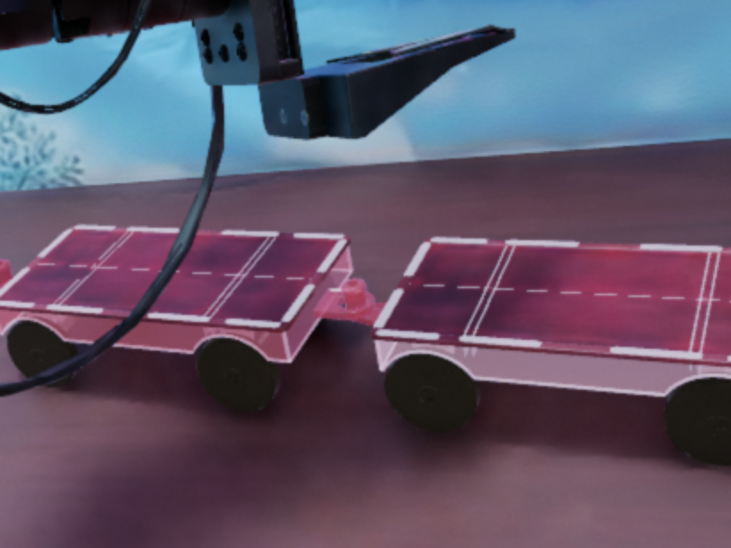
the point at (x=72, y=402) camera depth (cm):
49
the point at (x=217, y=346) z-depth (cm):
45
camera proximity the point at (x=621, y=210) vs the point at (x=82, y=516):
point at (x=82, y=516)
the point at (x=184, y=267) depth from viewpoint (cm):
49
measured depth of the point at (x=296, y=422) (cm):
46
